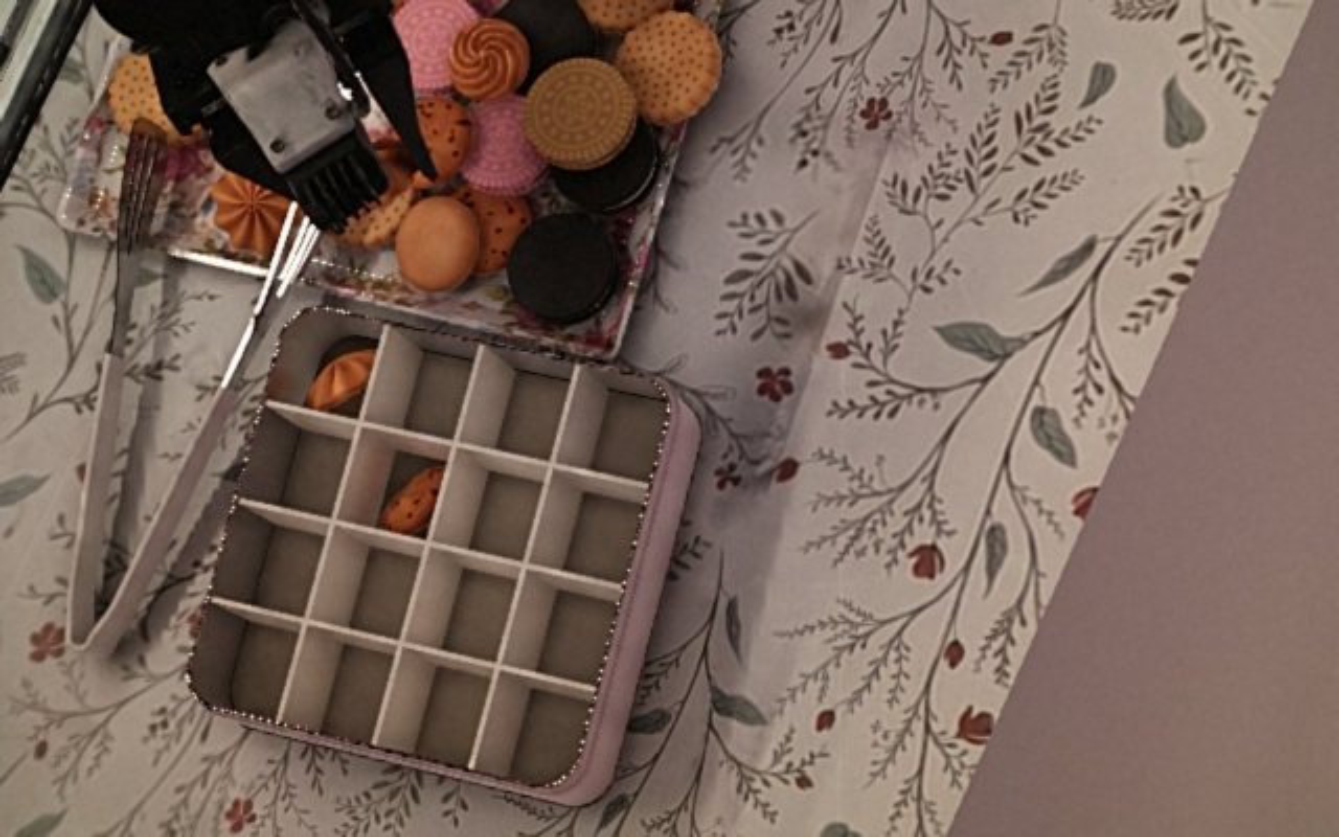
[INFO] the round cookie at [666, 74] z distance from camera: 5.8 ft
